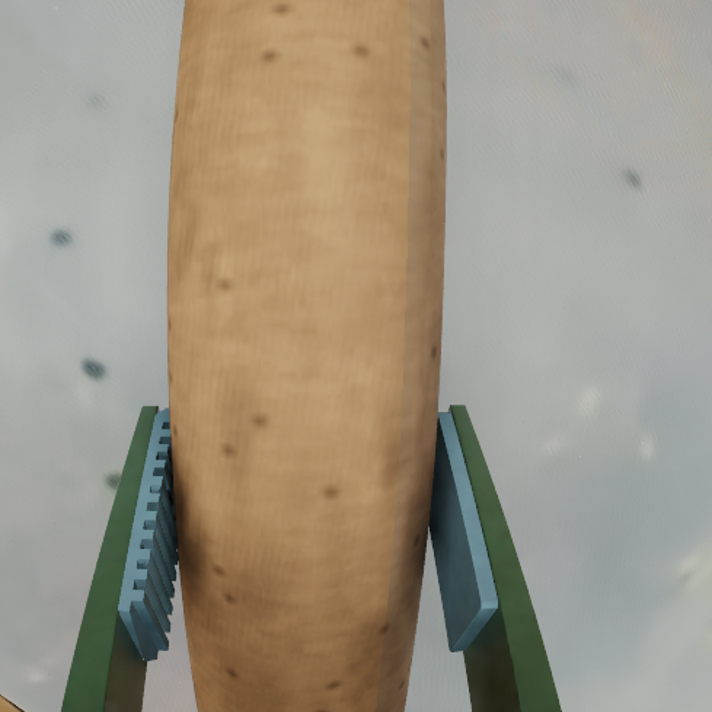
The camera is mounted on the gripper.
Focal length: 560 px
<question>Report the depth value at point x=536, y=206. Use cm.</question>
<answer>22.6 cm</answer>
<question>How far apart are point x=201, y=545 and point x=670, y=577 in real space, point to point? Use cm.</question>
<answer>28.7 cm</answer>
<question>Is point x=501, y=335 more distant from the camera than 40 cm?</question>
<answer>no</answer>
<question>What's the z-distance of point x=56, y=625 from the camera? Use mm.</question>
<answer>221 mm</answer>
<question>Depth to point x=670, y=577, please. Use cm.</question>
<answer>27.2 cm</answer>
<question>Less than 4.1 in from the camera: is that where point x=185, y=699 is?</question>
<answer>no</answer>
